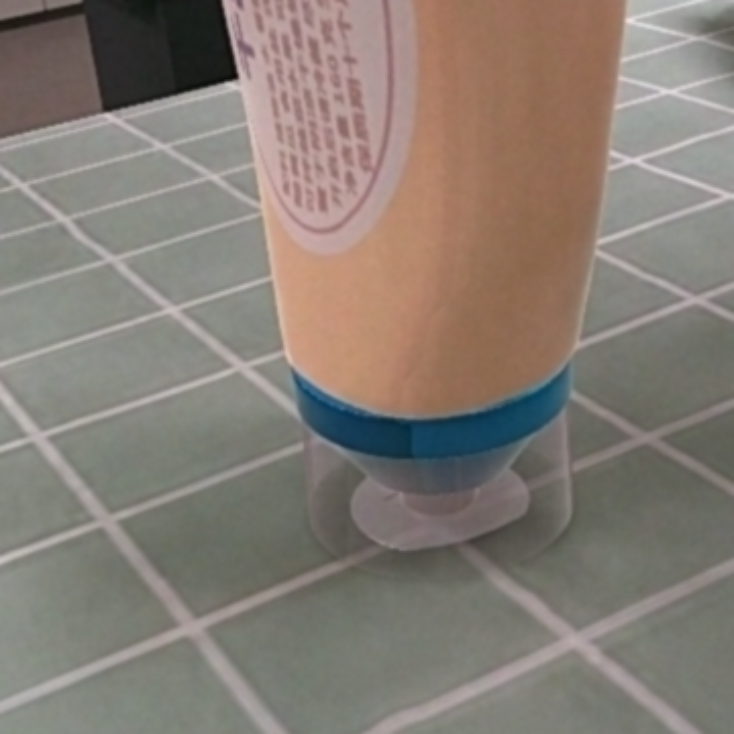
At what distance from the camera does point (333,359) appear?
Answer: About 20.7cm
Depth estimate for the beige sauce bottle at (418,27), please.
Answer: About 16.9cm
the camera and point (380,612) more than 50cm apart?
Answer: No
The beige sauce bottle at (418,27) is how far from point (264,673)?
Answer: About 9.8cm
